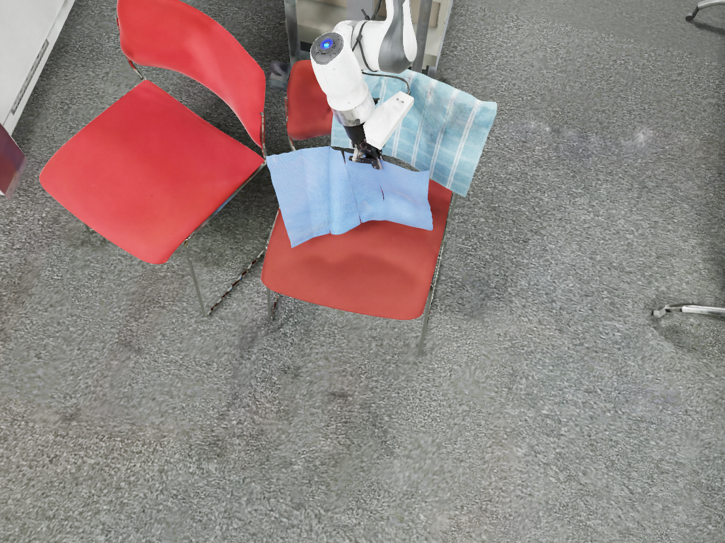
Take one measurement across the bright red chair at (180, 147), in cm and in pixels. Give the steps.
True size ≈ 60.5 cm
Edge pixels: (134, 255), (229, 33)
Size in the image = √((229 − 134)² + (255 − 33)²) = 241 px
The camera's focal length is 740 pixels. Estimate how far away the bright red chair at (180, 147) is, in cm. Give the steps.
Depth = focal length × true size ÷ size in the image = 740 × 60.5 ÷ 241 = 185.8 cm
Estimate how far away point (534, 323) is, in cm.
238.2
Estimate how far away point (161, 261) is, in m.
1.883
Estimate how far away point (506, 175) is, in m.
2.581
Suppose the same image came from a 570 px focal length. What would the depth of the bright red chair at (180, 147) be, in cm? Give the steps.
Depth = focal length × true size ÷ size in the image = 570 × 60.5 ÷ 241 = 143.1 cm
